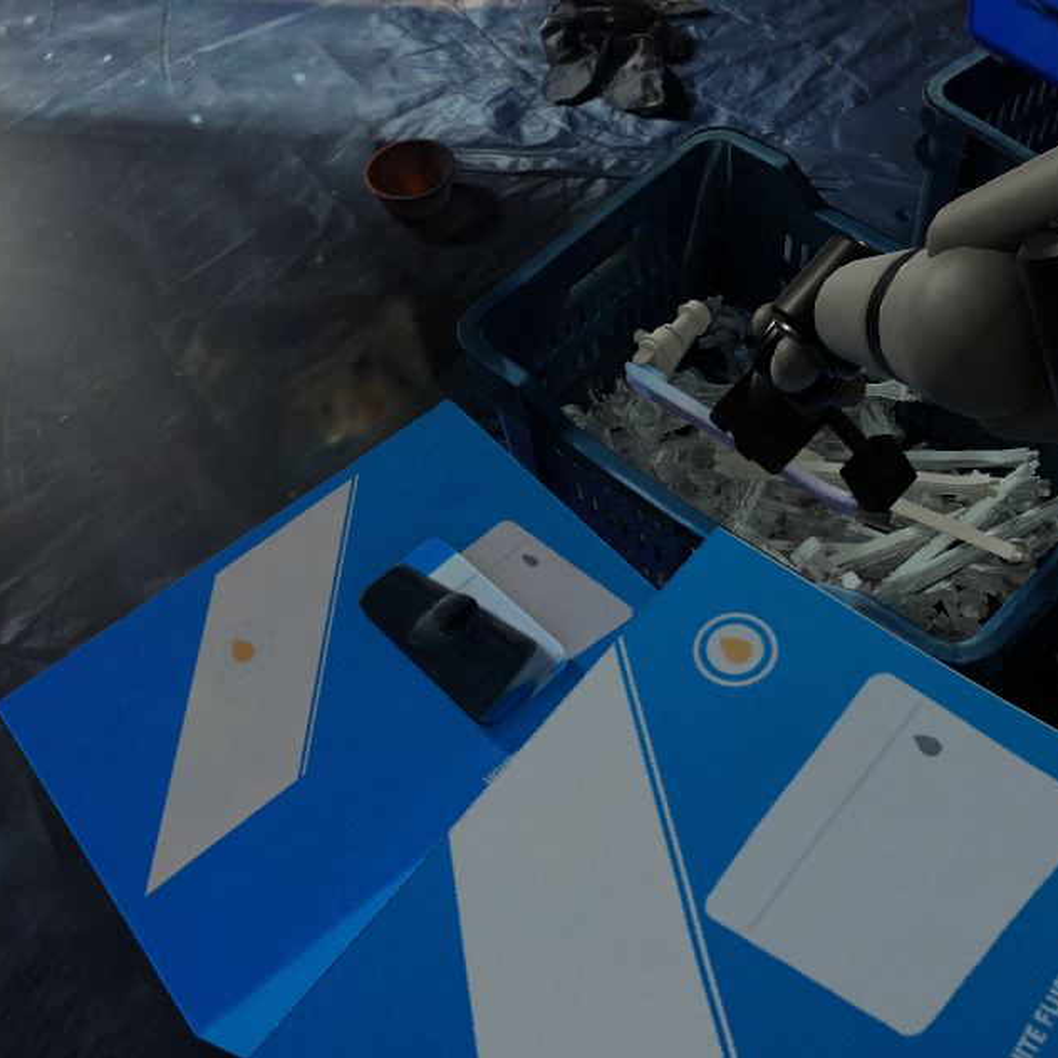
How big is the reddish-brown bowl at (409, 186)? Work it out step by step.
Actual size ≈ 11.0 cm
Edge pixels: (364, 178), (451, 178)
Size in pixels = 451 - 364 = 87 px
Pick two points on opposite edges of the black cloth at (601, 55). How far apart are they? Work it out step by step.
Actual size ≈ 18.7 cm
Edge pixels: (545, 55), (683, 55)
Size in pixels = 683 - 545 = 138 px
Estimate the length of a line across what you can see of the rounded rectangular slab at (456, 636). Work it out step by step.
Actual size ≈ 9.2 cm
Edge pixels: (422, 671), (501, 591)
Size in pixels = √((501 - 422)² + (671 - 591)²) = 112 px
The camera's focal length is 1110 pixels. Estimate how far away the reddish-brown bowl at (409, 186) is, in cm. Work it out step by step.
Distance = focal length × actual size / size in pixels = 1110 × 11.0 / 87 = 140.3 cm
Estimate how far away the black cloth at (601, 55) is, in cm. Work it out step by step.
Distance = focal length × actual size / size in pixels = 1110 × 18.7 / 138 = 150.4 cm
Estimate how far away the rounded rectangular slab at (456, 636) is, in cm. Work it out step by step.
Distance = focal length × actual size / size in pixels = 1110 × 9.2 / 112 = 91.2 cm
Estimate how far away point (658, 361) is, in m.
0.955
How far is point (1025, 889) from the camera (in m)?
0.619
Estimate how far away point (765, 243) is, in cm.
104.8
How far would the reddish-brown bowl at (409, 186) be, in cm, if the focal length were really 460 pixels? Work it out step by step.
Distance = focal length × actual size / size in pixels = 460 × 11.0 / 87 = 58.2 cm
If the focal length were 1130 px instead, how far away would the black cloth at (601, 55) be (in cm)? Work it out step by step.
Distance = focal length × actual size / size in pixels = 1130 × 18.7 / 138 = 153.1 cm
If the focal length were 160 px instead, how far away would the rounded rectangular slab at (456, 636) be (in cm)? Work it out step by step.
Distance = focal length × actual size / size in pixels = 160 × 9.2 / 112 = 13.1 cm
